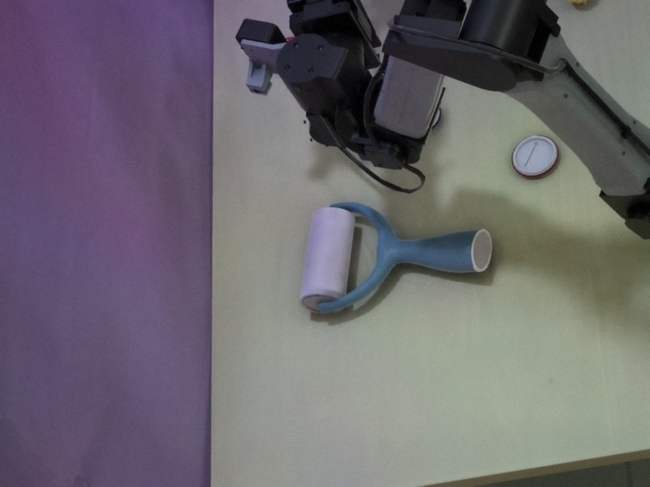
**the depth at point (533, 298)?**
about 2.26 m

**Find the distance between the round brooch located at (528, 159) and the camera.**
about 2.34 m

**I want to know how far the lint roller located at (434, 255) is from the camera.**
about 2.29 m

